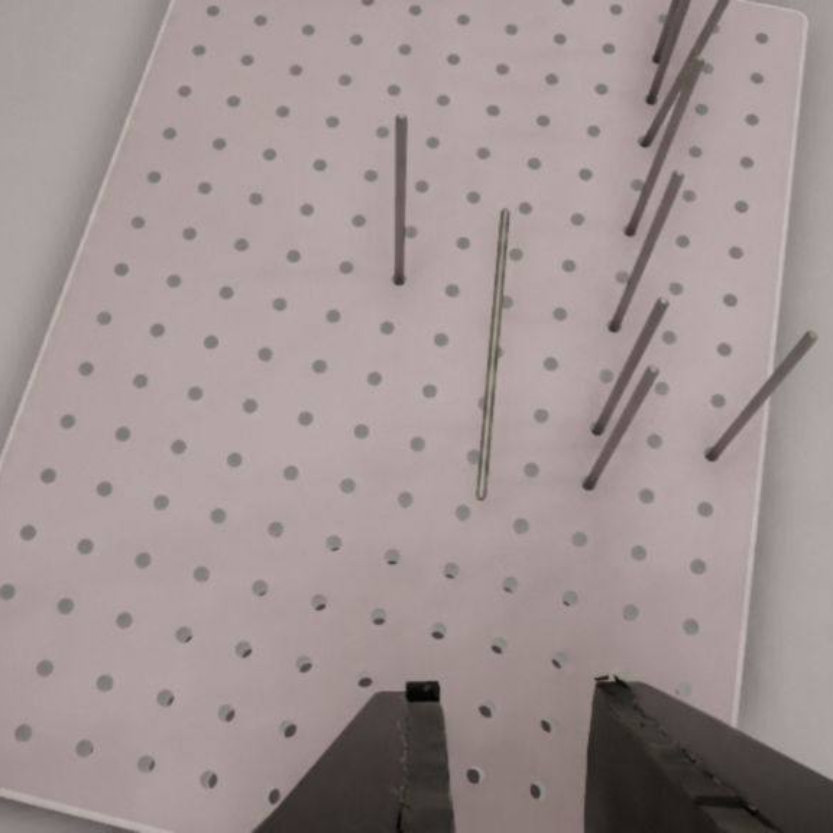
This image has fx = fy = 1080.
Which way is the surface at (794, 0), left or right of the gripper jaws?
right
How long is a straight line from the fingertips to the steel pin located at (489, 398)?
100 millimetres
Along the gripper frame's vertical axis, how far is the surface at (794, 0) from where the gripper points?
60 millimetres up
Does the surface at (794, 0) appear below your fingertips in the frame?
no
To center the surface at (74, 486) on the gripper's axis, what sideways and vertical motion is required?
64 millimetres left / 16 millimetres down
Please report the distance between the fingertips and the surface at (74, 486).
112 millimetres
